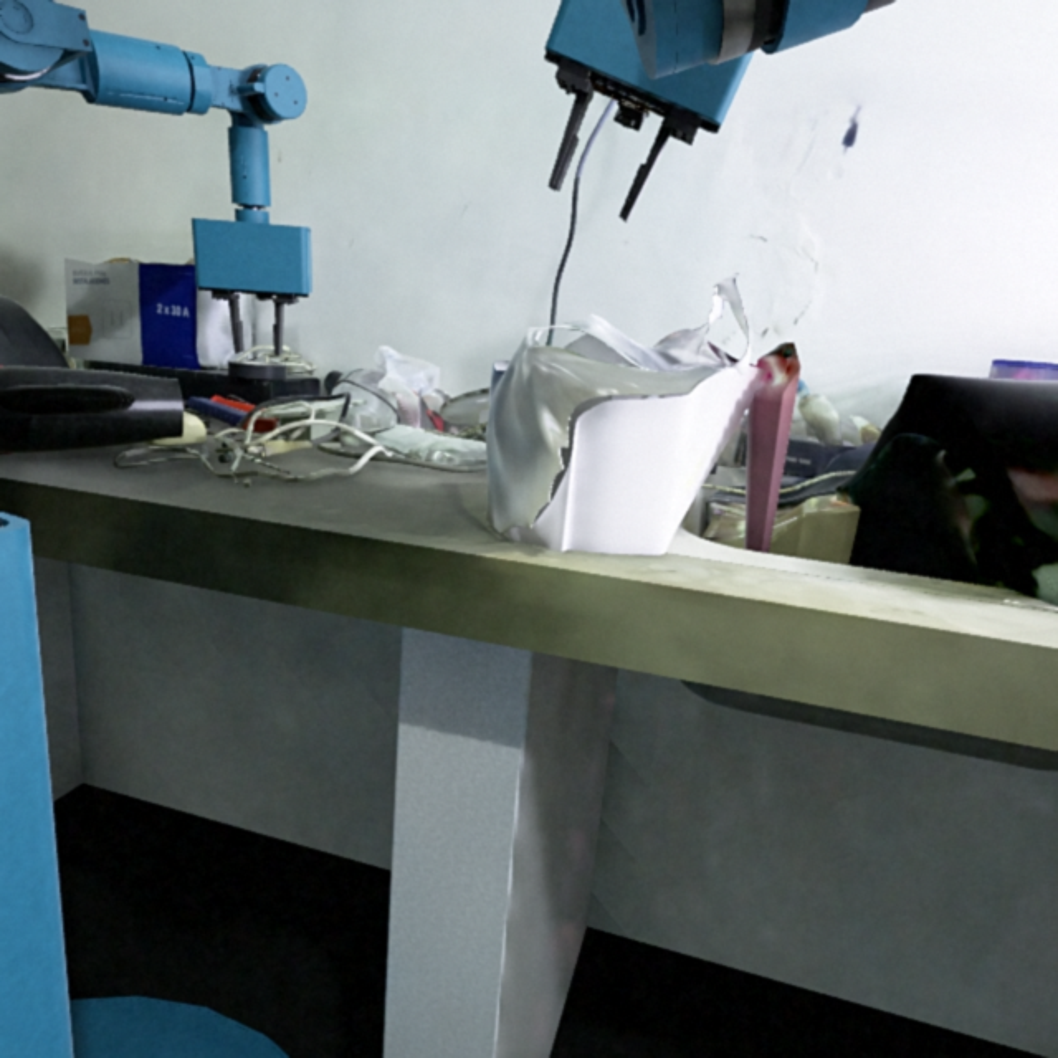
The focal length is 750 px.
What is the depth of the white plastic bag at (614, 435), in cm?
54.9
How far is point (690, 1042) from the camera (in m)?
1.08
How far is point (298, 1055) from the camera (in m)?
1.01
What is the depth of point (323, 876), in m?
1.34
